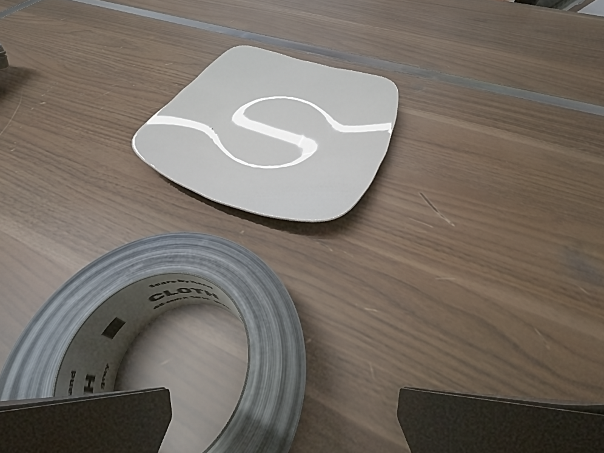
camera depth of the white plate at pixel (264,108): 30 cm
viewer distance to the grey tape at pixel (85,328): 14 cm
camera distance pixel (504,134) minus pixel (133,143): 6 cm
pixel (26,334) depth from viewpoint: 13 cm
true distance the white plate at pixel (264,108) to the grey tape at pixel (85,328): 25 cm
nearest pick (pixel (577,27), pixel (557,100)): pixel (557,100)
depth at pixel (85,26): 40 cm
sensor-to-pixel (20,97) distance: 31 cm
